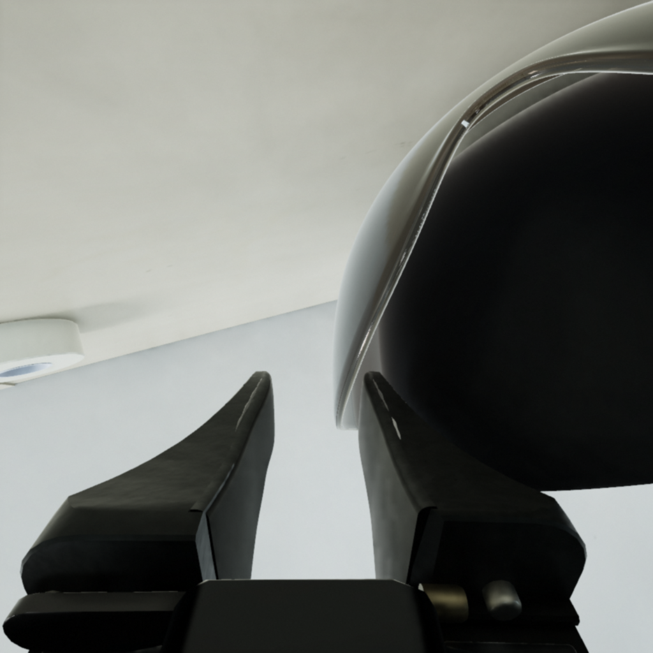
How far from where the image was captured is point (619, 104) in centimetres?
11.2

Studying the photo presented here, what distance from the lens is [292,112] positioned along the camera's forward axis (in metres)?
0.135

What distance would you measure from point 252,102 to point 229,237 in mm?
107

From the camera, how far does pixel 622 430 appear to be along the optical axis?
0.271 ft

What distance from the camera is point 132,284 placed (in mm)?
249

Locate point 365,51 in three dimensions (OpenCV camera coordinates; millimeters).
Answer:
(12, -82, 118)

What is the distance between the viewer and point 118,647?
5.0 centimetres

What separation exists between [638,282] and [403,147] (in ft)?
0.412

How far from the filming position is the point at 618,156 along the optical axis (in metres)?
0.101

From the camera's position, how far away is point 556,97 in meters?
0.138

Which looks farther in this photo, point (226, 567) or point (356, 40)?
point (356, 40)

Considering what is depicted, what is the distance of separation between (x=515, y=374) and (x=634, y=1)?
0.138 m

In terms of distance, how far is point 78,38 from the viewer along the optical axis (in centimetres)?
8.8

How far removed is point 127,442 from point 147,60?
457 millimetres

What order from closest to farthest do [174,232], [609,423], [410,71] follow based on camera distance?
[609,423]
[410,71]
[174,232]

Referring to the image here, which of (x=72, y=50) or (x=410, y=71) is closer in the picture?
(x=72, y=50)

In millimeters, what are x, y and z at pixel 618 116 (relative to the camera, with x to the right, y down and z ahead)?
(80, -58, 109)
